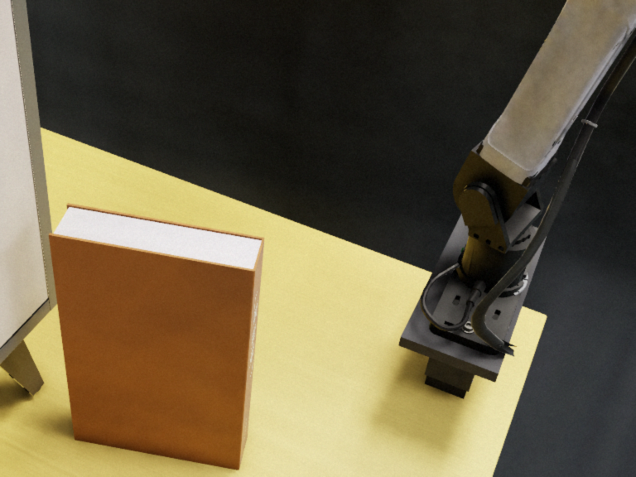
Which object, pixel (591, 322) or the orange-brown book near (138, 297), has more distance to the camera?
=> pixel (591, 322)
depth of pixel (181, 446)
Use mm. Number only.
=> 839
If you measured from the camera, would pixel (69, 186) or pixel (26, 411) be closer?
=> pixel (26, 411)
